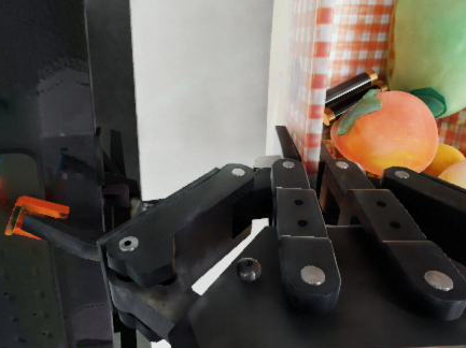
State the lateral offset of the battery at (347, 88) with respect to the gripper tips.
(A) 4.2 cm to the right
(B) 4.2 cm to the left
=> A
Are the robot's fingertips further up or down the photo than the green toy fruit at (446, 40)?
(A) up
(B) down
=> B
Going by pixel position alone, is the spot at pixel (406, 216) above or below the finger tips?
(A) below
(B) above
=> A
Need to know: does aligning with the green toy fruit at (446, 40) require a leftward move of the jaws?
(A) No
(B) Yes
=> A
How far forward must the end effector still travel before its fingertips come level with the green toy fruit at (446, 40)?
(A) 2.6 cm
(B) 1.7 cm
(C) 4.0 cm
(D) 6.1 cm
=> C
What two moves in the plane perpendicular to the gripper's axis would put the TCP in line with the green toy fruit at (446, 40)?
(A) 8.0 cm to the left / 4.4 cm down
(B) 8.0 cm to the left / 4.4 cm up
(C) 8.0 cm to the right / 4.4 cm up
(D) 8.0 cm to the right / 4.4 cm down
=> C
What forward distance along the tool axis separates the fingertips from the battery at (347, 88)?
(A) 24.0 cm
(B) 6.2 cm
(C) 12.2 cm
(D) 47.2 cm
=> B
